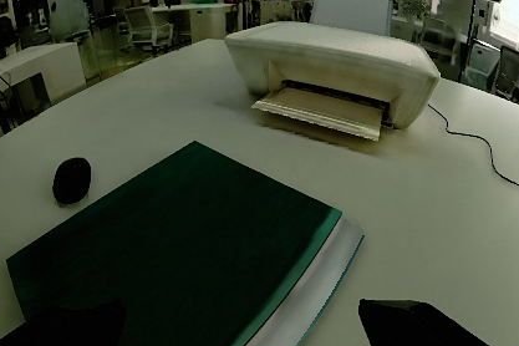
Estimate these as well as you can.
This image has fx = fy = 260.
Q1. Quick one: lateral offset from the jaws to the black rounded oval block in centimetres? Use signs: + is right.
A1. -23.7

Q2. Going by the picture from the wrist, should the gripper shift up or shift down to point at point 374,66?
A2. up

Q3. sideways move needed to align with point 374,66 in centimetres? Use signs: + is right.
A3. 21.7

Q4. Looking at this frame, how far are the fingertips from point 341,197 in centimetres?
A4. 29.2

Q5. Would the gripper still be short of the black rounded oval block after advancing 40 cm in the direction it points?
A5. No

